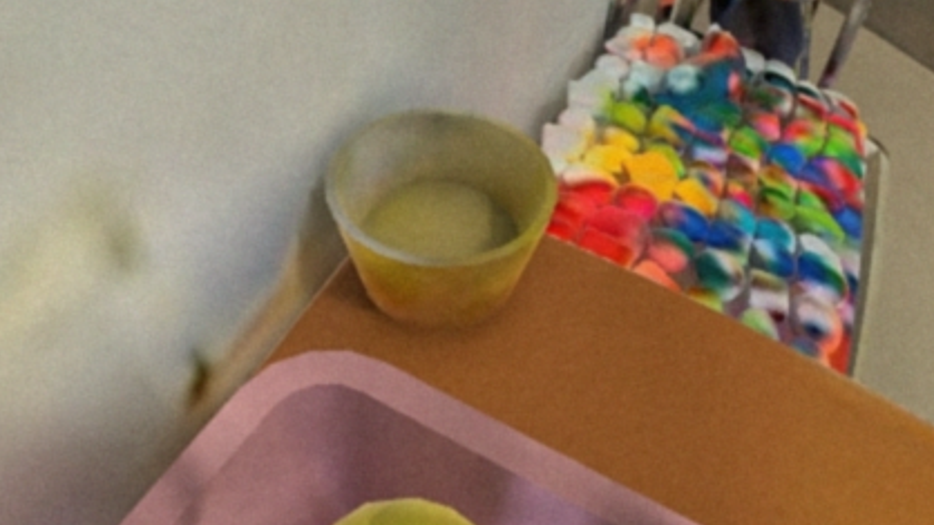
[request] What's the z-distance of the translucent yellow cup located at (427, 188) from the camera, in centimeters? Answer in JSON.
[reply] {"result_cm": 29.9}
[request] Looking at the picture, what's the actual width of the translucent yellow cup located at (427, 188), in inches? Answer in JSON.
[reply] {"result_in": 3.5}
